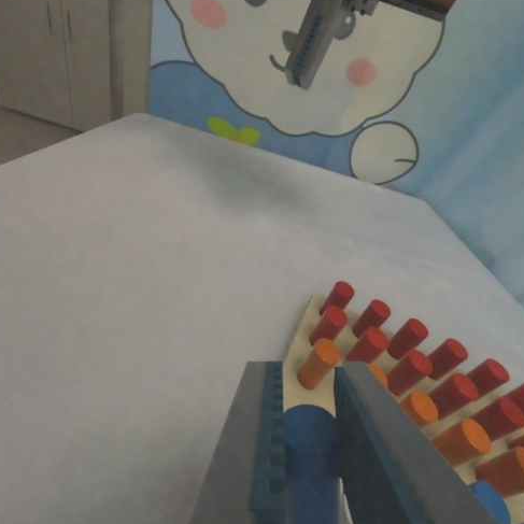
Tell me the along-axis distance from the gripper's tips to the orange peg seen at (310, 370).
79mm
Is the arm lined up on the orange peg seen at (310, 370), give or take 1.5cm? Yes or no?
No
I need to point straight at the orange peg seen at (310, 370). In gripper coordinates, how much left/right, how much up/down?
Right: 10mm, down: 23mm
